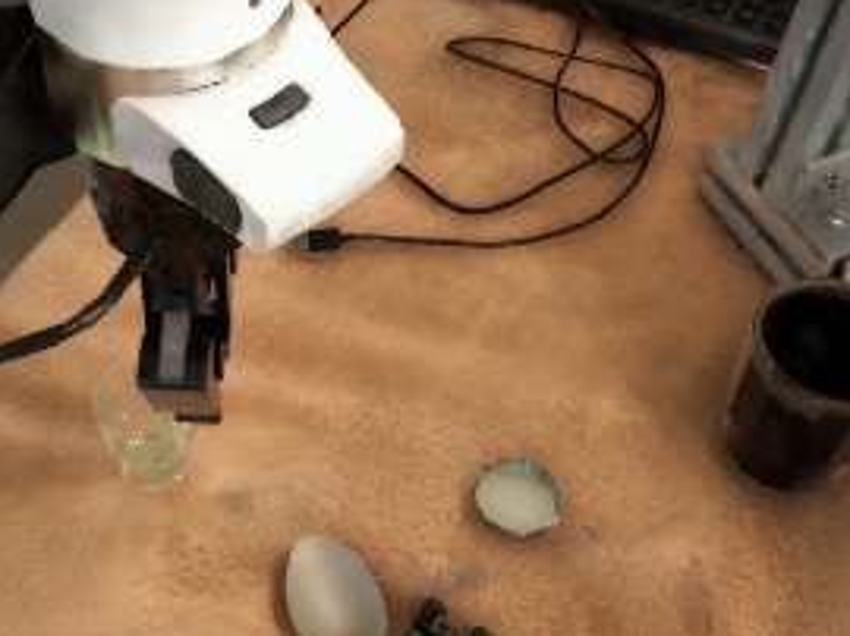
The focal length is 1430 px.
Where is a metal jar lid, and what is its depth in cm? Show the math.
Pixel: (508, 483)
Opposite edges: (473, 499), (562, 499)
Apparent size = 562 - 473 = 89 px
Real size ~ 4.4 cm
Depth = focal length * real size / apparent size = 1430 * 4.4 / 89 = 70.7 cm
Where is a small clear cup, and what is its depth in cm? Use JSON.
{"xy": [158, 461], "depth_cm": 67.7}
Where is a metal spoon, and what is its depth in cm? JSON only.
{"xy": [338, 577], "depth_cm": 67.3}
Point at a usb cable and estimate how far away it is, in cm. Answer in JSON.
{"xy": [328, 240], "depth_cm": 80.1}
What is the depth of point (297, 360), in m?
0.760
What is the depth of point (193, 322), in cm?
57.3
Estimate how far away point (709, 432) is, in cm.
72.9
